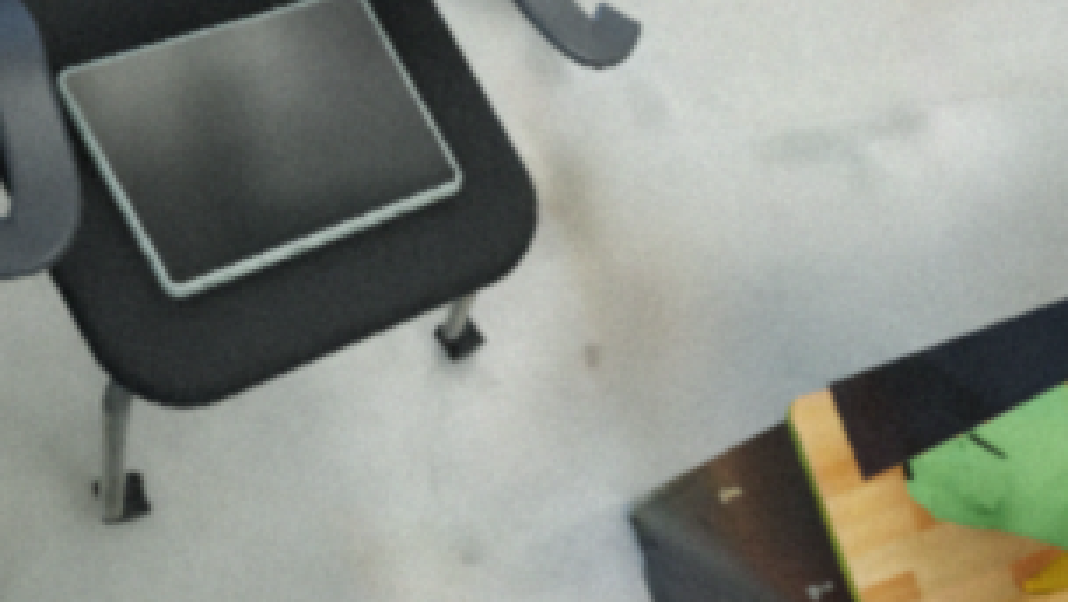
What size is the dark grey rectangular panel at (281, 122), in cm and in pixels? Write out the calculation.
Real size ≈ 29.8 cm
Edge pixels: (108, 190), (406, 75)
Size in the image = √((406 - 108)² + (190 - 75)²) = 319 px
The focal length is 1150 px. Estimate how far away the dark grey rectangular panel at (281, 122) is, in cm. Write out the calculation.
Depth = focal length × real size / size in the image = 1150 × 29.8 / 319 = 107.4 cm
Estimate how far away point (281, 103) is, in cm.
106.6
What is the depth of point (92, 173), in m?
1.009
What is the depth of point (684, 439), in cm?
168.8
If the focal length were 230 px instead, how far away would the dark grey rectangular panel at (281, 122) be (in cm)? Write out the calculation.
Depth = focal length × real size / size in the image = 230 × 29.8 / 319 = 21.5 cm
